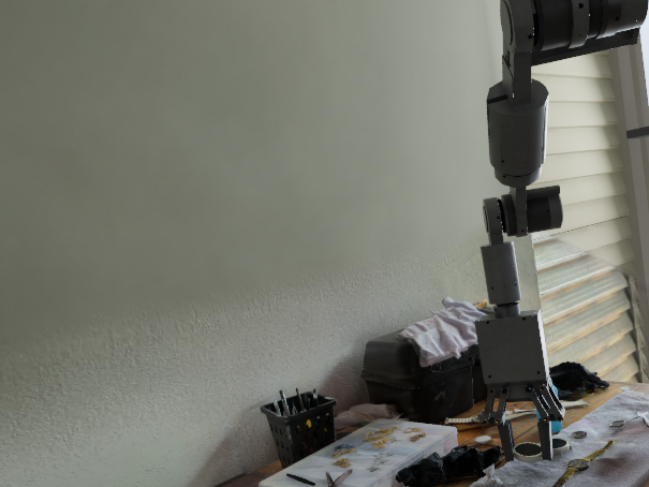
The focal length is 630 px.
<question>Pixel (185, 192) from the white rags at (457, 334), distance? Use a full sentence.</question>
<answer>Going straight from pixel (185, 192) to the white rags at (457, 334) covers 22.6in.</answer>
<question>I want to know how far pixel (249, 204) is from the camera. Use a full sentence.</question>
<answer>The range from the camera to pixel (249, 204) is 47.5in.</answer>
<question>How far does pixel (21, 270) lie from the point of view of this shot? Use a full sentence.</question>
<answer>The distance from the camera to pixel (21, 270) is 37.9in.</answer>
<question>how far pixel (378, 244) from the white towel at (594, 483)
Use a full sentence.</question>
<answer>Going straight from pixel (378, 244) to the white towel at (594, 483) covers 28.7in.</answer>
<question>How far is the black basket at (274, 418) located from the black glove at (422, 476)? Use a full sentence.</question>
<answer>The black basket at (274, 418) and the black glove at (422, 476) are 11.8in apart.</answer>
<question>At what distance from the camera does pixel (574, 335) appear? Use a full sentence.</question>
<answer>Pixel (574, 335) sits 81.3in from the camera.</answer>
